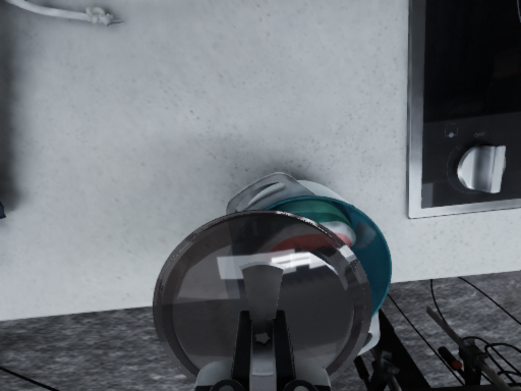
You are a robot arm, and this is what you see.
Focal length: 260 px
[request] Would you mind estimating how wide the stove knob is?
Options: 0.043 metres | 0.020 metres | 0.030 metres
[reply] 0.043 metres
